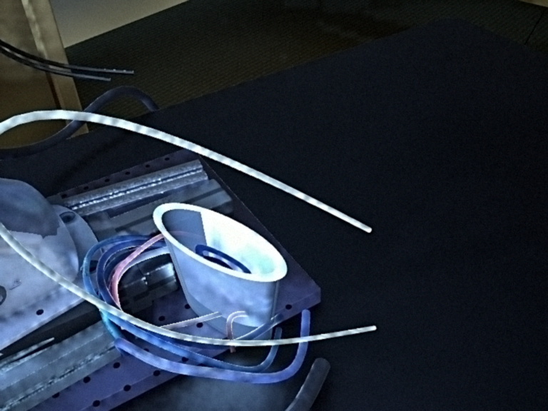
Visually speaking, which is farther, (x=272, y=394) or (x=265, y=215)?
(x=265, y=215)

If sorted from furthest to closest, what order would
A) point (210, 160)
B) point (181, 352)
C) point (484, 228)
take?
1. point (210, 160)
2. point (484, 228)
3. point (181, 352)

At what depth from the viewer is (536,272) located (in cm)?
56.0

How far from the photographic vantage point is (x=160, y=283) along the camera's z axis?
1.716ft

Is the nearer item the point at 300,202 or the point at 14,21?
the point at 300,202

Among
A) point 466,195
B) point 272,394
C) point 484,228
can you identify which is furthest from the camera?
point 466,195

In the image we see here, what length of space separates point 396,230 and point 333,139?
0.615ft

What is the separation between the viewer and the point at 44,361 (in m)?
0.443

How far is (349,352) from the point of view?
49.9 cm

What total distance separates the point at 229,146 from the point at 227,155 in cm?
2.1

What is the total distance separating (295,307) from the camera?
0.527 metres

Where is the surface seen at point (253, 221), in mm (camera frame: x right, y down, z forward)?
(-21, 17, 610)

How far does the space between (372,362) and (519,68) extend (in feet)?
1.955

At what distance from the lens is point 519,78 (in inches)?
33.67

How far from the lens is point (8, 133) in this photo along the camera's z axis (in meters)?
1.645

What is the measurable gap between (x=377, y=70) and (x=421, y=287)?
0.449 m

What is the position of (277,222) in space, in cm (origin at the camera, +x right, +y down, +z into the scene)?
(0.4, 1.9, 63.3)

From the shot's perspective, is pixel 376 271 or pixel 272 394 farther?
pixel 376 271

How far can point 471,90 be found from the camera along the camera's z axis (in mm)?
835

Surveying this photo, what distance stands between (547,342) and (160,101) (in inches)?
81.43

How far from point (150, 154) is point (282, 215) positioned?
0.214 meters

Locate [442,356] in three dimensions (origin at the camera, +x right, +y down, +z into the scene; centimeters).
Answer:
(14.3, 12.8, 49.2)

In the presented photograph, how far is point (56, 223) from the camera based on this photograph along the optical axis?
47.9 centimetres
